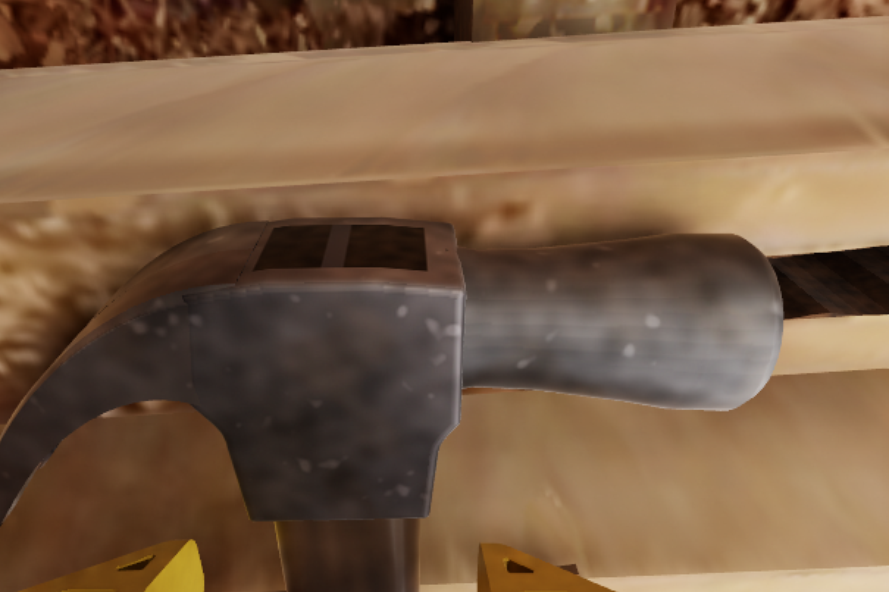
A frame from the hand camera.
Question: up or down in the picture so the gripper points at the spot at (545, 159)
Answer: up

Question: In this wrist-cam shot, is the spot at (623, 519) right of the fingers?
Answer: yes

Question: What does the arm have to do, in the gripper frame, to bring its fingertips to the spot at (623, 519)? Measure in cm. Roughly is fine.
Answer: right 7cm; down 2cm; forward 4cm

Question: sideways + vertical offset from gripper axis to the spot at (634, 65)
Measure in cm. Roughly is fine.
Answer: right 8cm; up 9cm

